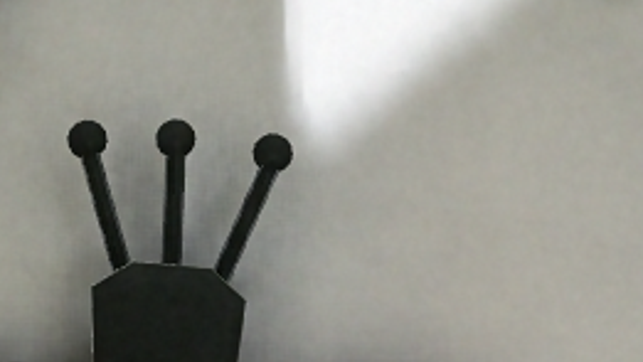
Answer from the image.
the point at (136,360) vs the point at (545,225) nearer: the point at (136,360)
nearer the camera, the point at (126,296) or the point at (558,92): the point at (126,296)
distance camera to the point at (3,25): 109 millimeters
lens-to-point at (516,129) distance: 114 millimeters
the point at (92,3) distance from lens: 110 millimeters
the point at (136,360) to the point at (3,25) straight line: 42 millimeters
